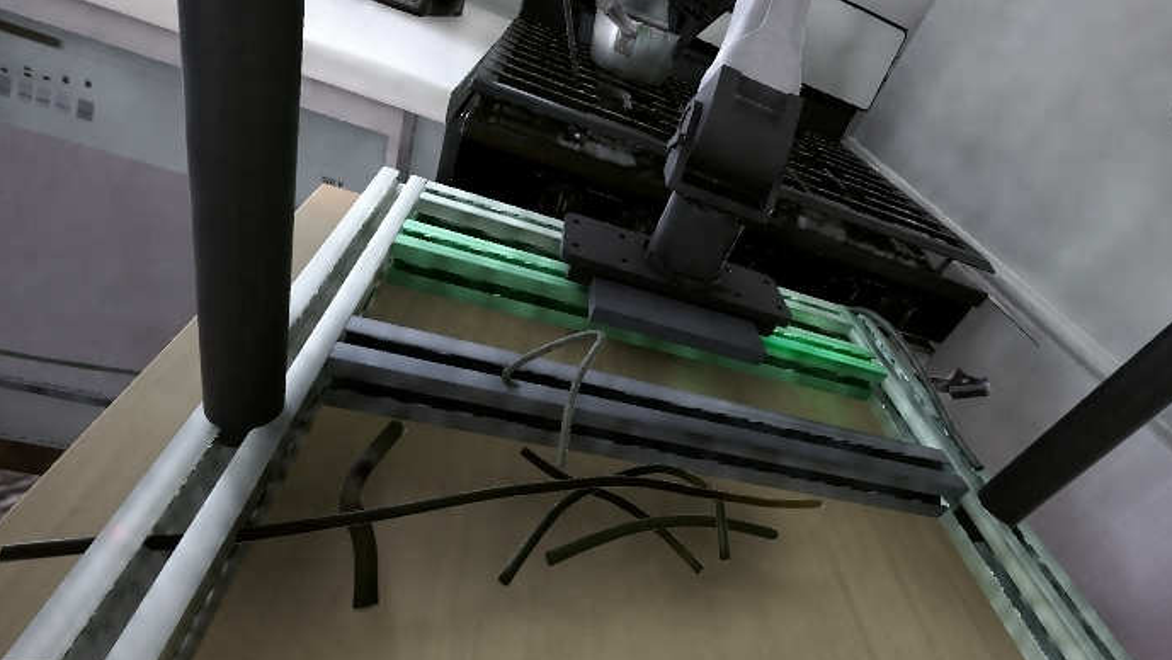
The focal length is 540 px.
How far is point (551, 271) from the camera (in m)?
0.438
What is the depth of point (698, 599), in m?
0.287
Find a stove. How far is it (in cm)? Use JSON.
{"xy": [662, 108], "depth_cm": 82.6}
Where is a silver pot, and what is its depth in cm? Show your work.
Position in the image: (645, 51)
Edge pixels: (593, 25), (673, 64)
Span in pixels = sqrt((673 - 593)**2 + (64 - 25)**2) = 89 px
True span ~ 13.6 cm
Depth = focal length * true span / span in pixels = 540 * 13.6 / 89 = 82.5 cm
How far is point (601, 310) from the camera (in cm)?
38.3
